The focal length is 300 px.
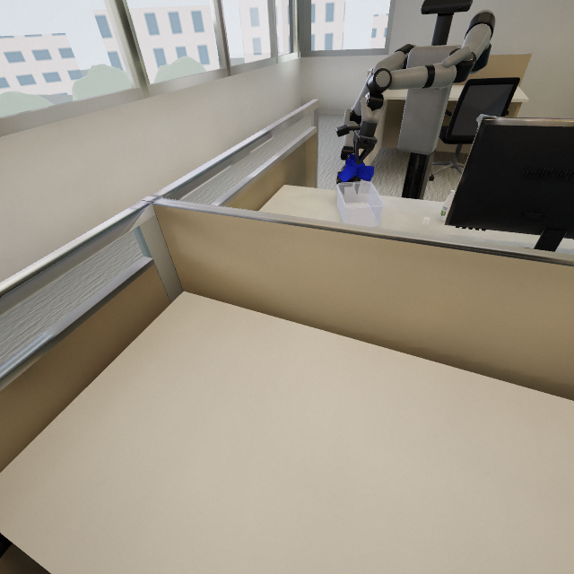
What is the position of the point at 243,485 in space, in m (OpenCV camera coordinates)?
(-0.077, 0.352, 0.540)

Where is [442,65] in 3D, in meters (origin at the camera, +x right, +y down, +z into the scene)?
(0.504, -0.716, 0.986)

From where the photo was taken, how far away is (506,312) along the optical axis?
0.616m

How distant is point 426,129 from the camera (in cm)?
139.7

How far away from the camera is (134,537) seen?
0.491 metres

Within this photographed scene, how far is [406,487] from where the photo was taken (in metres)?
0.526

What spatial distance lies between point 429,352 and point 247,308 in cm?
51.1

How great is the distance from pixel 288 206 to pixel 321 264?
73.2cm

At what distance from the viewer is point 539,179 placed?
0.780 metres

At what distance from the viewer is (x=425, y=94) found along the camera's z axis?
1327 millimetres

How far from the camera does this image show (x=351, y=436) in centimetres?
59.5

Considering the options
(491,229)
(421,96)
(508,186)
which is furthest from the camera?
(421,96)

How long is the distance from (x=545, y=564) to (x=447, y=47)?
1.551 meters

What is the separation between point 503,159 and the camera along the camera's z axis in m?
0.776

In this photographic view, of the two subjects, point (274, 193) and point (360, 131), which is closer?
point (360, 131)

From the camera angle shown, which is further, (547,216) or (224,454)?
(547,216)

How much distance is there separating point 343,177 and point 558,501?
1.087 m

